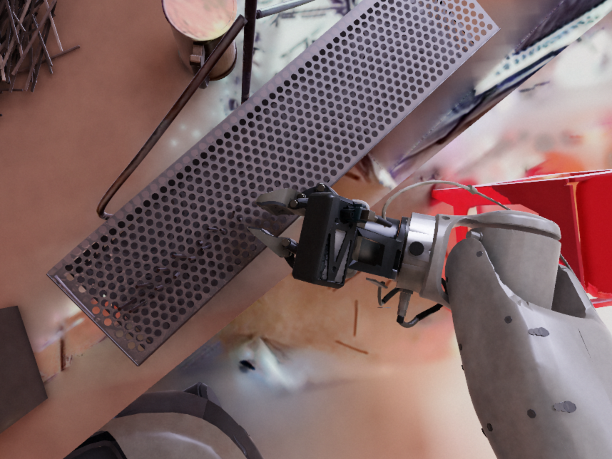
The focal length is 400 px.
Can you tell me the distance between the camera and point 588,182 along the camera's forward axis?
2.419 ft

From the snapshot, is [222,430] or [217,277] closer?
[217,277]

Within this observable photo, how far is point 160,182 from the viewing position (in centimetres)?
45.1

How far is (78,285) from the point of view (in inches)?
17.02

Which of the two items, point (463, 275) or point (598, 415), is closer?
point (598, 415)

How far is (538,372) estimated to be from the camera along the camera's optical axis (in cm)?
26.4

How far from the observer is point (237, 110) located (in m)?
0.47

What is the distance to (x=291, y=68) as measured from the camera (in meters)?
0.48

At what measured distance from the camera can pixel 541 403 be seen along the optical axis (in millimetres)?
257

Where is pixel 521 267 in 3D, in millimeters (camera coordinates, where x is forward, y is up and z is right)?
(334, -31, 177)

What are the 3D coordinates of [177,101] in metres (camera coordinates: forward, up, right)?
(0.352, 0.113, -0.113)

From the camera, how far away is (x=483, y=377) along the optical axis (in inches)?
11.66

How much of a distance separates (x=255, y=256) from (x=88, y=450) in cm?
62.0

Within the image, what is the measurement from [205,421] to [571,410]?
0.69 metres

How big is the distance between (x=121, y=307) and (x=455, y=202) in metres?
0.88

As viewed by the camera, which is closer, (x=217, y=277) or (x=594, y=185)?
(x=217, y=277)

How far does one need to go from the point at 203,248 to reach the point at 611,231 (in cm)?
73.8
